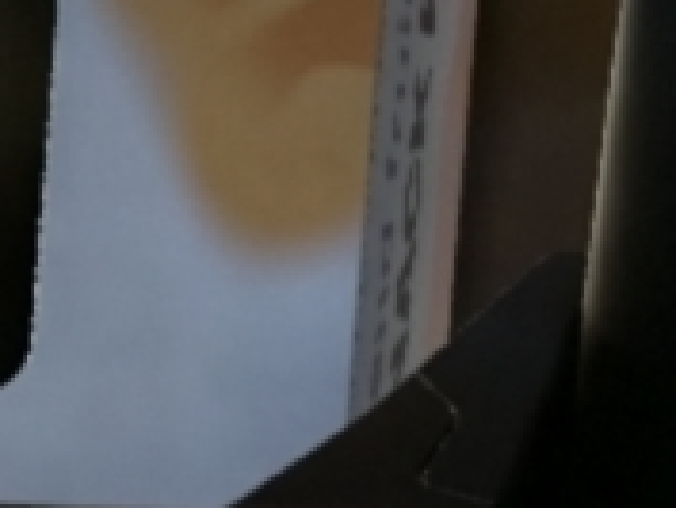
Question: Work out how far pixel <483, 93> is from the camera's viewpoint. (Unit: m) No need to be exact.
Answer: 0.20

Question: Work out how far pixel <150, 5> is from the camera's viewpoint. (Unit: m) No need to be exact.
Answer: 0.10

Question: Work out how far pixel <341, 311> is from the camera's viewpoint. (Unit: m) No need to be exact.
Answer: 0.10

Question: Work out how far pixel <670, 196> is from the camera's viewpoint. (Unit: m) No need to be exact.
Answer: 0.07

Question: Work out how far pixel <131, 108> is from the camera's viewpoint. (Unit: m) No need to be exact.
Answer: 0.10

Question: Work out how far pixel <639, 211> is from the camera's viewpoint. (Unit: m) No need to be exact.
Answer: 0.08

